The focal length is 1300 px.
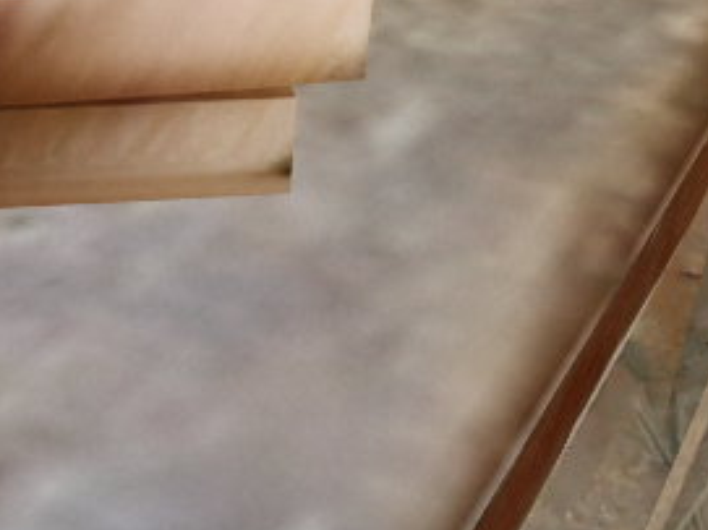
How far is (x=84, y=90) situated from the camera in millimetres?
262

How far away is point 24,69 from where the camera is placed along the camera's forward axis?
25.6 centimetres

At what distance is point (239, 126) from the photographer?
0.27 m

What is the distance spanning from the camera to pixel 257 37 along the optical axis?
26.7 centimetres

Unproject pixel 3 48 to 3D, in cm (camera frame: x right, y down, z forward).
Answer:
(-6.9, -4.3, 25.2)

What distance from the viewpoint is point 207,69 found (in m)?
0.27

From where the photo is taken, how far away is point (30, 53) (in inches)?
10.02

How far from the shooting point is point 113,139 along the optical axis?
0.27m

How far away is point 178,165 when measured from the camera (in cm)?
27.2

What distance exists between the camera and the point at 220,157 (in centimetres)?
27.3

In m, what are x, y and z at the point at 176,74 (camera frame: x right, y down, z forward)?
(-0.036, -0.039, 0.266)
